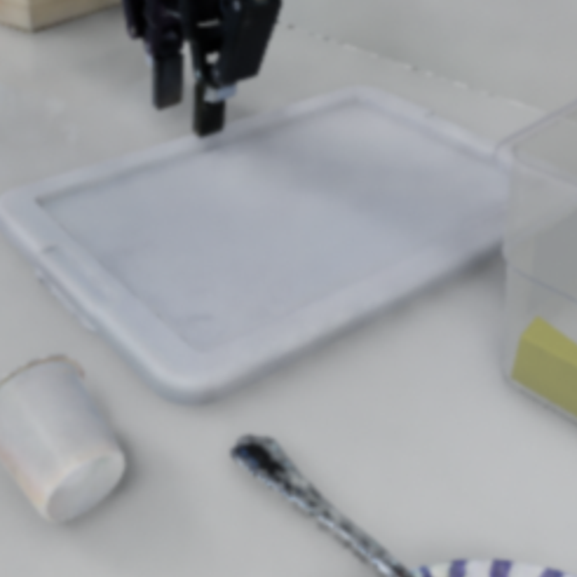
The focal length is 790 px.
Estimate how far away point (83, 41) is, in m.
0.75
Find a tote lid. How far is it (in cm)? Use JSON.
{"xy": [231, 219], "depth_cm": 47.0}
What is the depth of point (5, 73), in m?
0.68
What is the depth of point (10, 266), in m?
0.44
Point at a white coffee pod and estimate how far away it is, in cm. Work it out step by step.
Position in the image: (69, 465)
Edges: (4, 375), (108, 492)
Size in pixels = sqrt((108 - 4)**2 + (492 - 375)**2) = 157 px
True size ~ 6.0 cm
Depth = focal length * true size / size in pixels = 790 * 6.0 / 157 = 30.2 cm
